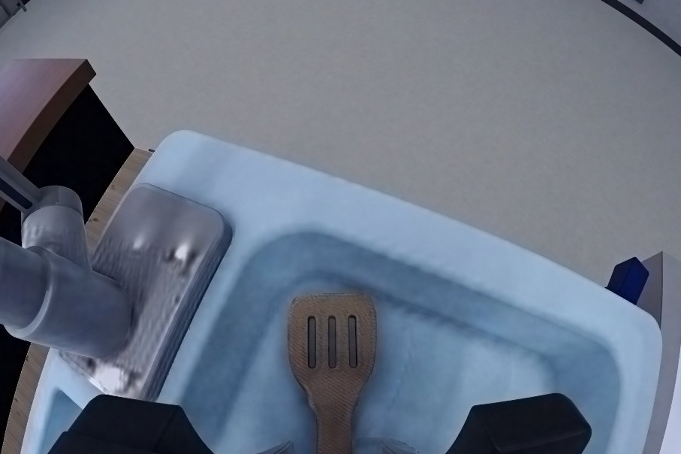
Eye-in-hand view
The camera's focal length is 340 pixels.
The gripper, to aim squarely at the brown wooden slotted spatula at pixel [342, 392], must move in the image up.
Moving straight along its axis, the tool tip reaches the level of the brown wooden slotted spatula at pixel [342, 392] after 0.017 metres.
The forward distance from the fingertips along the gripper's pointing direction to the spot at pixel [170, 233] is 0.008 metres.
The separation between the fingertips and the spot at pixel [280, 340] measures 0.060 metres.
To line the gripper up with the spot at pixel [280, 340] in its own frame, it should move 0.028 metres left and 0.037 metres up.
